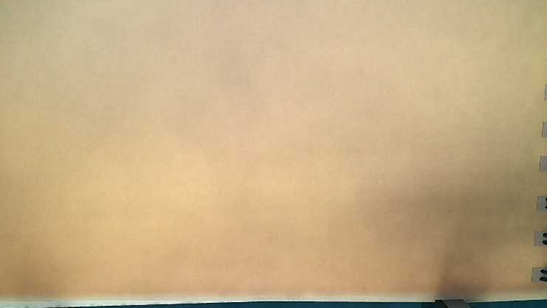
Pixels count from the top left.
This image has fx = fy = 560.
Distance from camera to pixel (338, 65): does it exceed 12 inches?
no

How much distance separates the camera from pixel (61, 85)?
4.9 inches

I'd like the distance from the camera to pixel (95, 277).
5.1 inches

